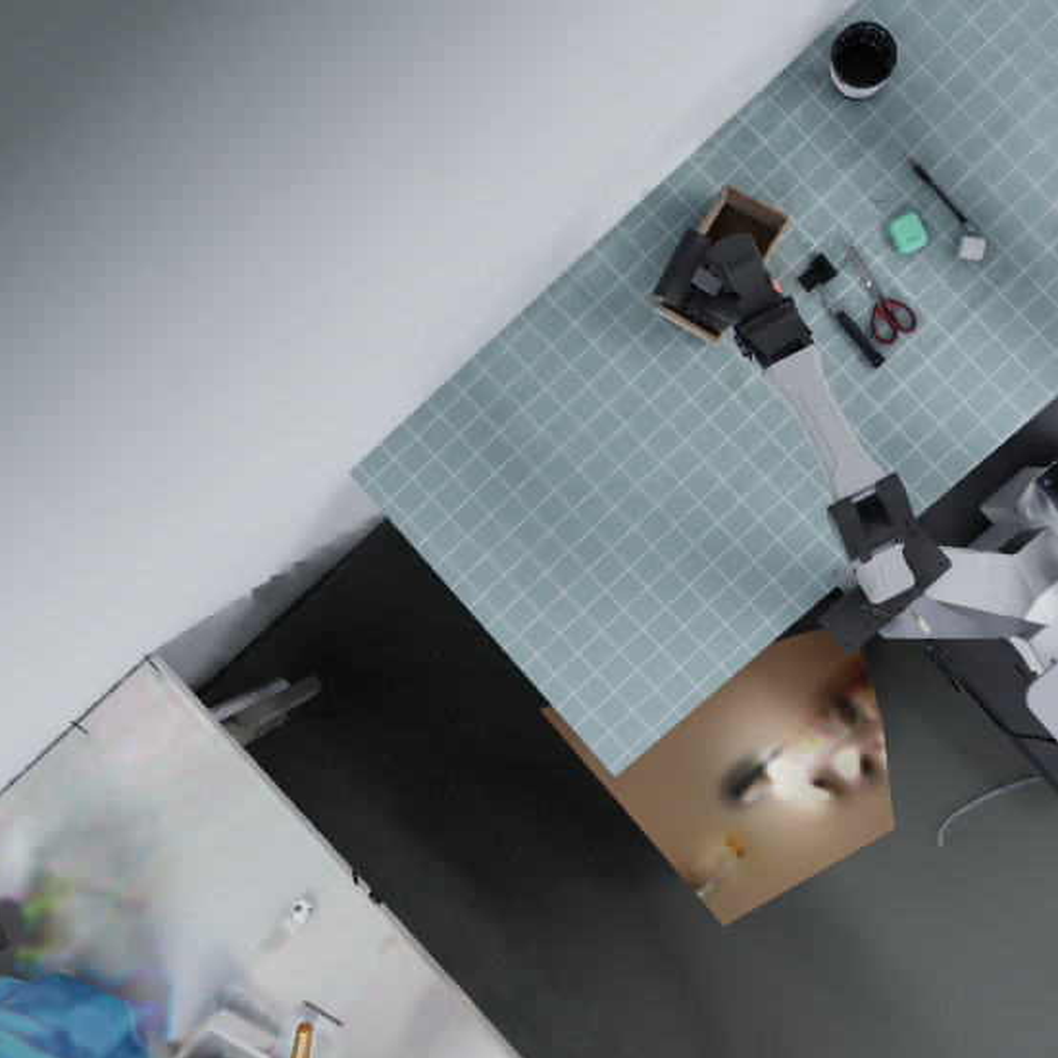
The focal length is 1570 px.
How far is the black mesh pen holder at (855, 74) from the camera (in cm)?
222.9
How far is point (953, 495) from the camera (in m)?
2.801
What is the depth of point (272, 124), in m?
1.009
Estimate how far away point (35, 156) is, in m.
0.811
